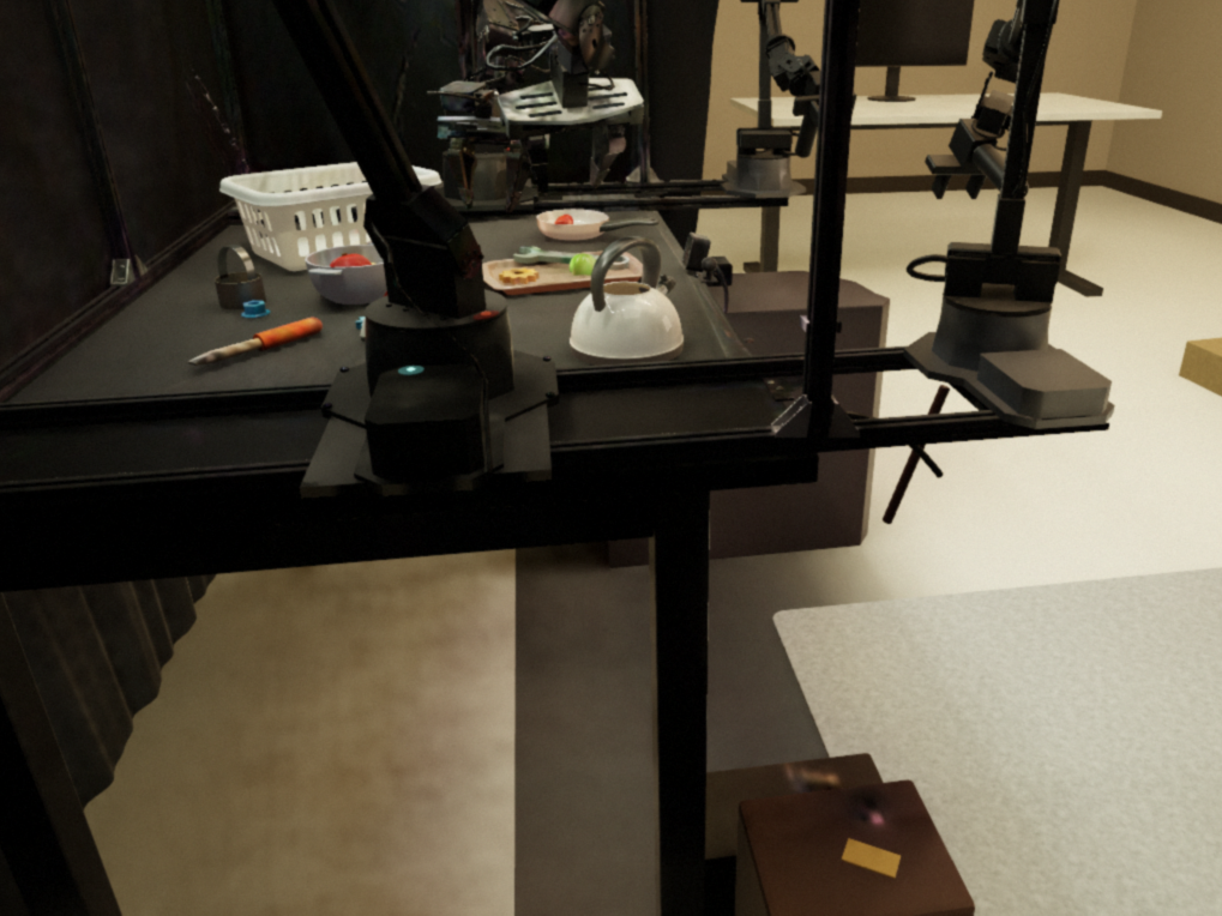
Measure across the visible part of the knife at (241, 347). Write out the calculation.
Actual size ≈ 15.2 cm
Edges: (189, 363), (321, 323)
Apparent size = √((321 - 189)² + (363 - 323)²) = 138 px
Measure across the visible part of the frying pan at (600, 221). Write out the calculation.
Actual size ≈ 19.2 cm
Edges: (537, 224), (656, 224)
Apparent size = 656 - 537 = 119 px
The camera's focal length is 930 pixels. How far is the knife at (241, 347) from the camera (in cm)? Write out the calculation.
Depth = focal length × actual size / apparent size = 930 × 15.2 / 138 = 102.4 cm
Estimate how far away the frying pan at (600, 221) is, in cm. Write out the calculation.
Depth = focal length × actual size / apparent size = 930 × 19.2 / 119 = 150.1 cm
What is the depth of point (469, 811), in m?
1.408
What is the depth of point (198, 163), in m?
1.531
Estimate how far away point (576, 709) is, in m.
1.610
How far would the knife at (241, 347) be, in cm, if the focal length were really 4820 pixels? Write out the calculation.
Depth = focal length × actual size / apparent size = 4820 × 15.2 / 138 = 530.9 cm
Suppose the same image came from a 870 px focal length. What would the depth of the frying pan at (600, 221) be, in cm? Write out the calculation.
Depth = focal length × actual size / apparent size = 870 × 19.2 / 119 = 140.4 cm
